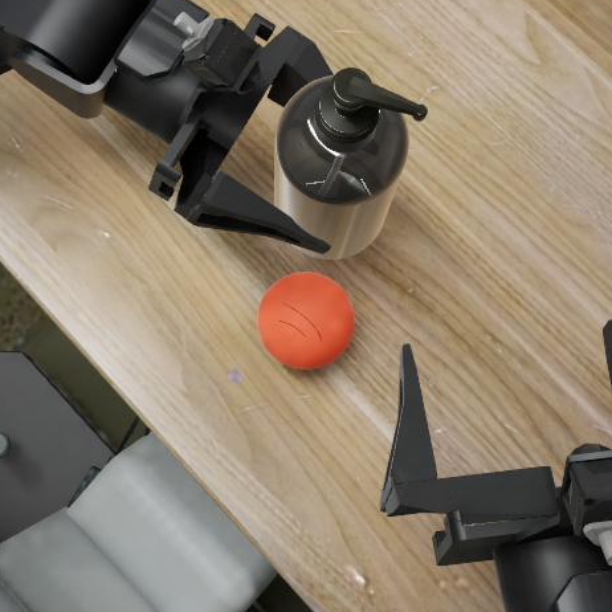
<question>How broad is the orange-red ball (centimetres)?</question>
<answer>6.0 centimetres</answer>
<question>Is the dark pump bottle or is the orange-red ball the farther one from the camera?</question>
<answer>the orange-red ball</answer>
